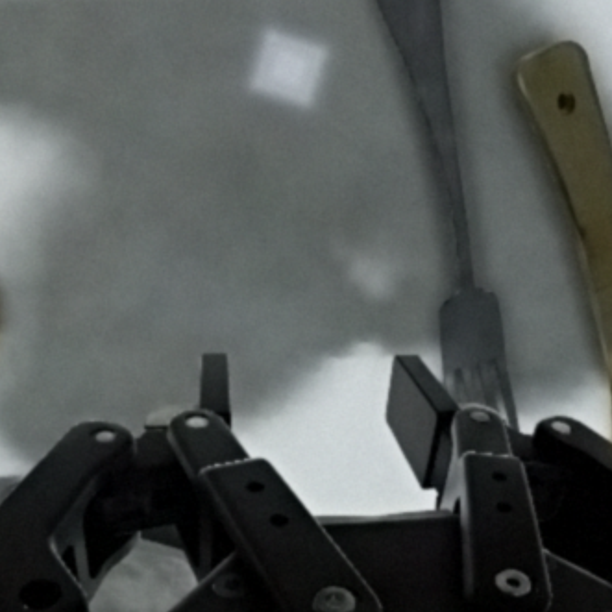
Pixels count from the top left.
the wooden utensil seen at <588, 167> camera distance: 8.0 inches
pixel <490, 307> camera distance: 8.8 inches
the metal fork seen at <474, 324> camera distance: 8.9 inches
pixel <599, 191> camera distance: 8.2 inches
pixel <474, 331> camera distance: 9.0 inches
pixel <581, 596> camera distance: 3.1 inches
